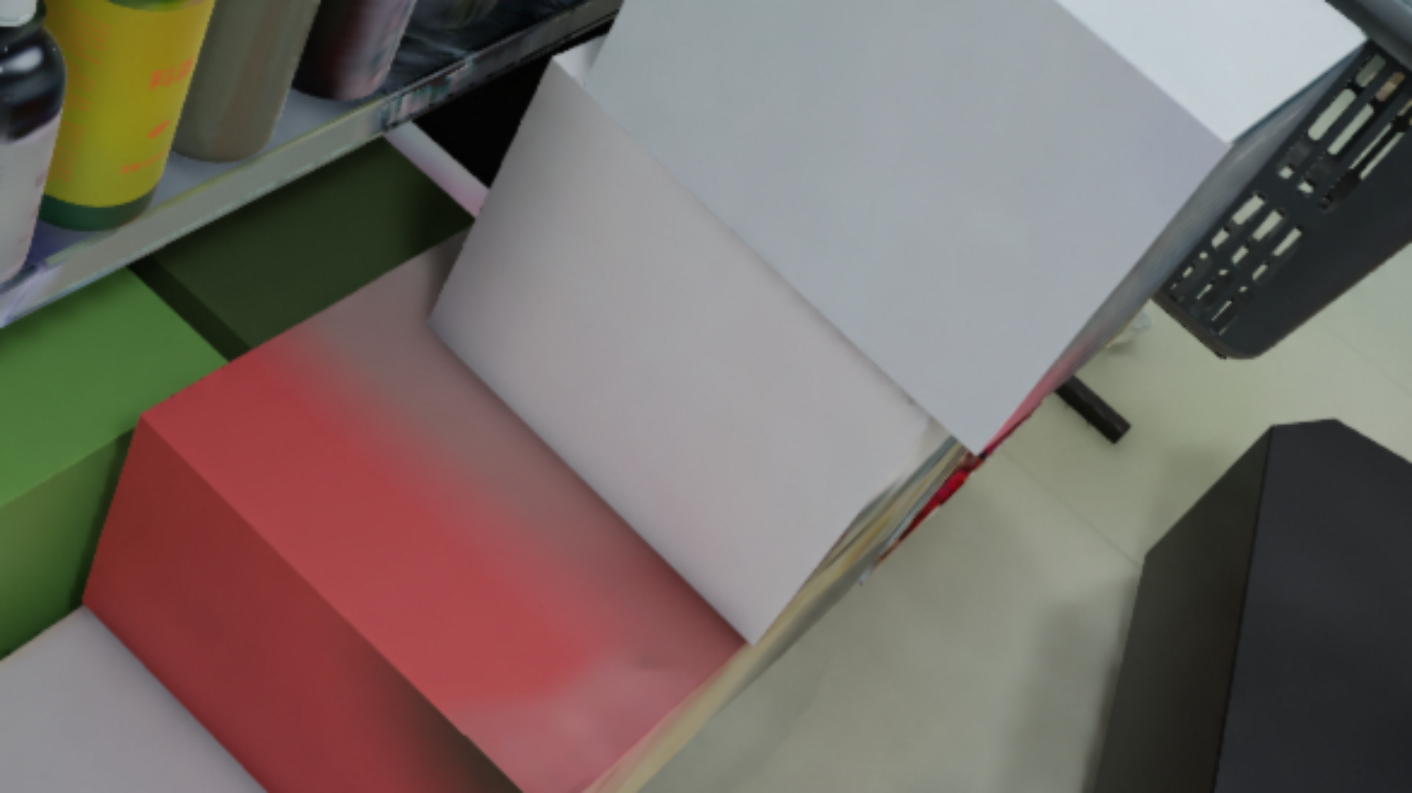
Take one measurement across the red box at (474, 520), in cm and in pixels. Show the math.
Actual span ~ 33.1 cm
Edge pixels: (289, 329), (688, 740)
Span in the image = sqrt((688 - 289)**2 + (740 - 329)**2) = 573 px
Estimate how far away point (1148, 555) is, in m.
2.000
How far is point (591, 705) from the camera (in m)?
1.066
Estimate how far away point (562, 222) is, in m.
1.087
